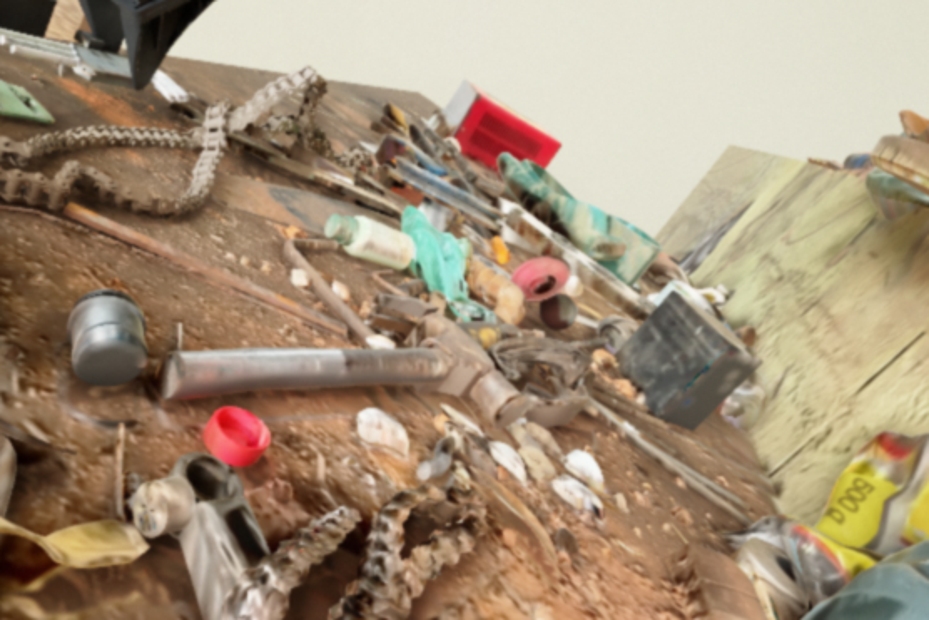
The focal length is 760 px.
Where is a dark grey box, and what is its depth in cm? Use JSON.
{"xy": [697, 368], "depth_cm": 73.6}
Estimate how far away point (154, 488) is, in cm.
27.3
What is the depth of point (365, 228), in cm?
65.4
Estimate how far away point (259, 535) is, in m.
0.288
